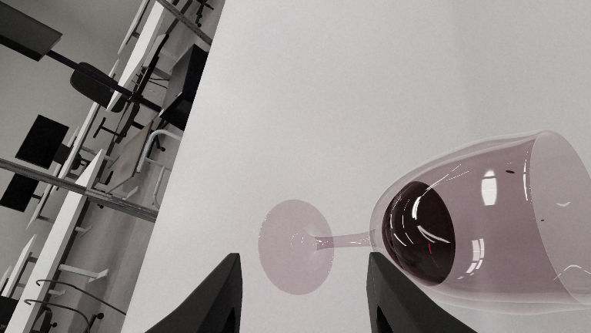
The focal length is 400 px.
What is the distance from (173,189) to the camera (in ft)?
2.54

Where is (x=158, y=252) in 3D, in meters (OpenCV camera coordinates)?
(-0.240, 0.150, 0.692)

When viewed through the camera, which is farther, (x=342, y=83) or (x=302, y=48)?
(x=302, y=48)

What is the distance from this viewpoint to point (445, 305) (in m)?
0.23

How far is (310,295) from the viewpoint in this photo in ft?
1.09

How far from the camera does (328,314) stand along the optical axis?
1.010ft

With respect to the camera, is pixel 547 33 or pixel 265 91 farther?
pixel 265 91

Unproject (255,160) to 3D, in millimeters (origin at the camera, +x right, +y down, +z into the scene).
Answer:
(-53, -8, 528)

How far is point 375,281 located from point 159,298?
22.46 inches

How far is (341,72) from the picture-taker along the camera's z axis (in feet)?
1.46

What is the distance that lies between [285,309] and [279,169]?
167mm

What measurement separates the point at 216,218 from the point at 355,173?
10.48 inches

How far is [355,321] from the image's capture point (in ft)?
0.93

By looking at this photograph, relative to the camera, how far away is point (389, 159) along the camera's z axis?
324 millimetres

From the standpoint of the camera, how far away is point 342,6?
50.9cm

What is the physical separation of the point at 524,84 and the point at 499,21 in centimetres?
6.6

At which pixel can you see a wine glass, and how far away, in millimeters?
(491,225), 151 millimeters

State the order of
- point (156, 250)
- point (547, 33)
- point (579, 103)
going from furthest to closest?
point (156, 250) → point (547, 33) → point (579, 103)
